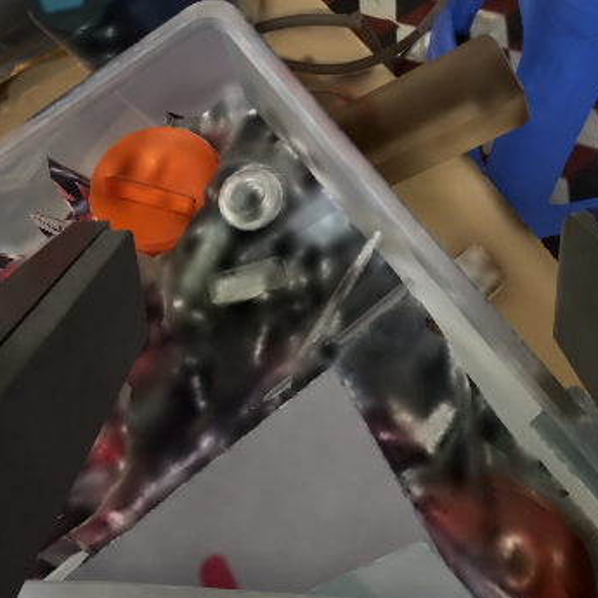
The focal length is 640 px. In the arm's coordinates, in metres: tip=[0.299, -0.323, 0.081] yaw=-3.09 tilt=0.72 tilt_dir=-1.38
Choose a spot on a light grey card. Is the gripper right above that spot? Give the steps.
Light grey card: pixel (304, 512)
Where the gripper would land: (372, 338)
Error right in the picture ≈ -0.012 m
Error up in the picture ≈ -0.029 m
Picture right, in the arm's axes = (cos(yaw), sin(yaw)) = (cos(-3.09), sin(-3.09)) = (-0.999, -0.052)
Picture up, in the arm's axes = (-sin(yaw), cos(yaw)) = (0.052, -0.999)
Move = error right × picture right + error up × picture up = -0.012 × (-0.999, -0.052) + (-0.029) × (0.052, -0.999) = (0.010, 0.030) m
Target = tip + move = (0.299, -0.323) + (0.010, 0.030) = (0.309, -0.293) m
Length of the move = √(0.010² + 0.030²) = 0.032 m
Lined up (within 0.02 m)? 0.032 ≥ 0.02, so no
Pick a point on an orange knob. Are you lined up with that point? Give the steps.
Orange knob: pixel (139, 196)
Where the gripper would land: (372, 338)
Error right in the picture ≈ -0.046 m
Error up in the picture ≈ 0.031 m
Picture right, in the arm's axes = (cos(yaw), sin(yaw)) = (cos(-3.09), sin(-3.09)) = (-0.999, -0.052)
Picture up, in the arm's axes = (-sin(yaw), cos(yaw)) = (0.052, -0.999)
Move = error right × picture right + error up × picture up = -0.046 × (-0.999, -0.052) + 0.031 × (0.052, -0.999) = (0.048, -0.029) m
Target = tip + move = (0.299, -0.323) + (0.048, -0.029) = (0.347, -0.352) m
Length of the move = √(0.048² + (-0.029)²) = 0.056 m
Lined up (within 0.02 m)? 0.056 ≥ 0.02, so no
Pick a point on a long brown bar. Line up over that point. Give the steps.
Long brown bar: pixel (387, 122)
Where the gripper would land: (372, 338)
Error right in the picture ≈ 0.004 m
Error up in the picture ≈ 0.073 m
Picture right, in the arm's axes = (cos(yaw), sin(yaw)) = (cos(-3.09), sin(-3.09)) = (-0.999, -0.052)
Picture up, in the arm's axes = (-sin(yaw), cos(yaw)) = (0.052, -0.999)
Move = error right × picture right + error up × picture up = 0.004 × (-0.999, -0.052) + 0.073 × (0.052, -0.999) = (0.000, -0.073) m
Target = tip + move = (0.299, -0.323) + (0.000, -0.073) = (0.299, -0.396) m
Length of the move = √(0.000² + (-0.073)²) = 0.073 m
Lined up already (within 0.02 m)? 0.073 ≥ 0.02, so no
